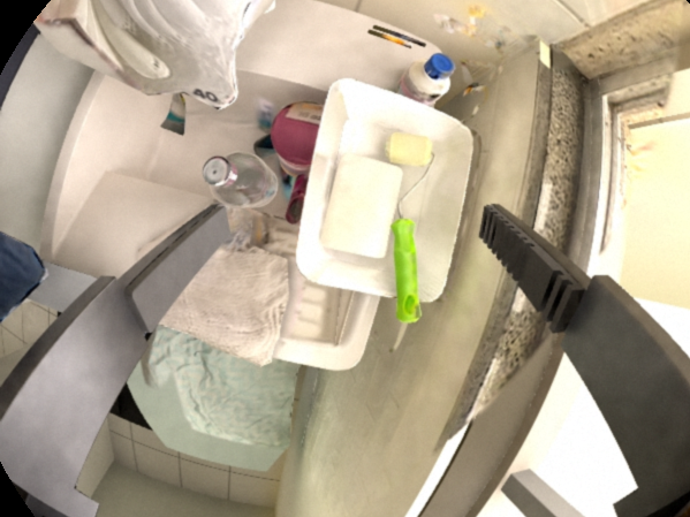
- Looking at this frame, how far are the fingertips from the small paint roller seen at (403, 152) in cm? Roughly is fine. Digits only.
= 23
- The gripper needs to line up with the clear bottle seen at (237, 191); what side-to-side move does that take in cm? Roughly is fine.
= 14 left
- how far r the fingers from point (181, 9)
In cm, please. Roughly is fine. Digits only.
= 22
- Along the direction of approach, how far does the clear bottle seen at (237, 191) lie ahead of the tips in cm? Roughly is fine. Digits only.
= 21
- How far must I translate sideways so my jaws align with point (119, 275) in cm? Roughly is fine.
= 32 left
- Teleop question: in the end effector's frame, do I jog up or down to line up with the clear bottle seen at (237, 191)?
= down
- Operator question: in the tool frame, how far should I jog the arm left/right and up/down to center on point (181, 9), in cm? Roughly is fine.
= 13 left / 14 up
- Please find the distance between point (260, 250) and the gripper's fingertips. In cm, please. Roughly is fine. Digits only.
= 30
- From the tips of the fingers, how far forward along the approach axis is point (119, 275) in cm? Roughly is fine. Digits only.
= 15
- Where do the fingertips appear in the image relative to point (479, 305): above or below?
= above
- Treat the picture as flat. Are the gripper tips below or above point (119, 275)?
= above
